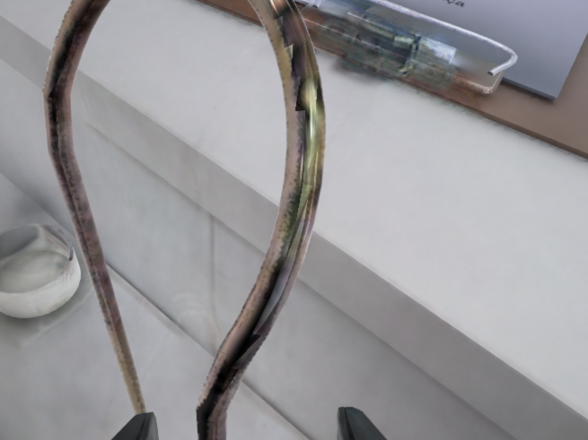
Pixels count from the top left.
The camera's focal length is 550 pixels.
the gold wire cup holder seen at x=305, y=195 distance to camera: 5.7 cm.
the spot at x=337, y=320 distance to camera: 21.9 cm.
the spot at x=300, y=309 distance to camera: 23.4 cm.
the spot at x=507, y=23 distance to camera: 29.4 cm.
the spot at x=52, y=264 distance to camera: 36.4 cm.
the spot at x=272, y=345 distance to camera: 27.2 cm.
